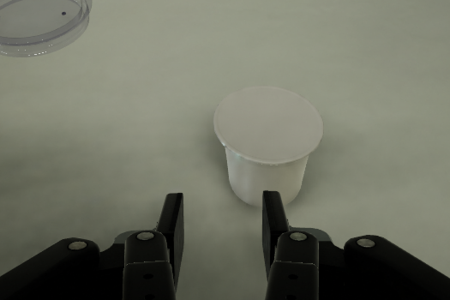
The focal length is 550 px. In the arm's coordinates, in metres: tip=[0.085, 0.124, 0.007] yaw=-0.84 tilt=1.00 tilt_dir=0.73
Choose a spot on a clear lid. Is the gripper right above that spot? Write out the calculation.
Clear lid: pixel (30, 7)
Where the gripper would land: (223, 285)
Gap right in the image ≈ -0.136 m
Gap up in the image ≈ 0.205 m
Image right, in the arm's axes = (cos(yaw), sin(yaw)) = (cos(-0.84), sin(-0.84)) = (0.667, -0.745)
Image up, in the arm's axes = (-sin(yaw), cos(yaw)) = (0.745, 0.667)
Move = gap right × image right + gap up × image up = -0.136 × (0.667, -0.745) + 0.205 × (0.745, 0.667) = (0.062, 0.238) m
New position = tip + move = (0.085, 0.124) + (0.062, 0.238) = (0.147, 0.362) m
Length of the move = √(0.062² + 0.238²) = 0.246 m
Lined up (within 0.02 m)? 0.246 ≥ 0.02, so no
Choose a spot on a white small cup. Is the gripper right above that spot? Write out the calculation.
White small cup: pixel (265, 121)
Where the gripper would land: (223, 285)
Gap right in the image ≈ 0.019 m
Gap up in the image ≈ 0.056 m
Image right, in the arm's axes = (cos(yaw), sin(yaw)) = (cos(-0.84), sin(-0.84)) = (0.667, -0.745)
Image up, in the arm's axes = (-sin(yaw), cos(yaw)) = (0.745, 0.667)
Move = gap right × image right + gap up × image up = 0.019 × (0.667, -0.745) + 0.056 × (0.745, 0.667) = (0.054, 0.023) m
New position = tip + move = (0.085, 0.124) + (0.054, 0.023) = (0.139, 0.147) m
Length of the move = √(0.054² + 0.023²) = 0.059 m
Lined up (within 0.02 m)? 0.059 ≥ 0.02, so no
